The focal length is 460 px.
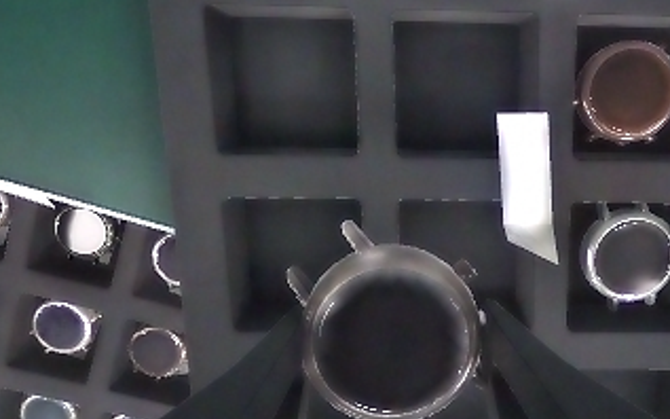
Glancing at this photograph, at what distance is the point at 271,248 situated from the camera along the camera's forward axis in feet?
0.699

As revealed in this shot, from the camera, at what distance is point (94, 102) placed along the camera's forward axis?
0.218 m

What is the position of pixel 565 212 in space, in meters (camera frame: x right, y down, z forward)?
(0.091, 0.001, 0.168)

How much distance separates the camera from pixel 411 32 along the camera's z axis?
18.3 cm

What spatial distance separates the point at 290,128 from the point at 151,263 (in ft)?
0.621

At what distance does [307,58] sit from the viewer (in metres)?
0.191

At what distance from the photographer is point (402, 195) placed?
174mm

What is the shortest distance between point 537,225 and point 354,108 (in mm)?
89

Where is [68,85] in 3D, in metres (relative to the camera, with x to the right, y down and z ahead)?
(-0.114, -0.056, 0.218)

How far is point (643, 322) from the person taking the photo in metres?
0.183

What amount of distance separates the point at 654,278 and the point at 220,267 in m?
0.180

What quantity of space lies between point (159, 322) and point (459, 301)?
275mm

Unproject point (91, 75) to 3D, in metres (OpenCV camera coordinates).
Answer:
(-0.104, -0.061, 0.215)

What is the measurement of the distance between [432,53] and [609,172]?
0.279 ft

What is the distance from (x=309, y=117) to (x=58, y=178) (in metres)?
0.121

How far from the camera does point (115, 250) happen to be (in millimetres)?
349

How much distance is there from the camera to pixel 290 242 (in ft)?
0.693

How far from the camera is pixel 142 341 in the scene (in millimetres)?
347
